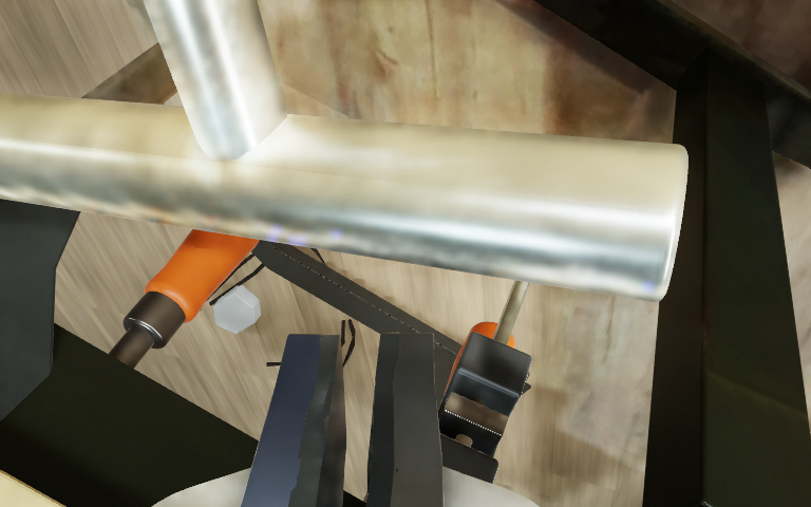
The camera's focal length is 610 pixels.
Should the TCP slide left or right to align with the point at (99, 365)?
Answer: Left
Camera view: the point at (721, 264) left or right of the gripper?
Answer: Right
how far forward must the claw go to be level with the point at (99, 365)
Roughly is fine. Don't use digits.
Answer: Three inches
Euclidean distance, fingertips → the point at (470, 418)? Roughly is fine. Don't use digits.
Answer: Four inches
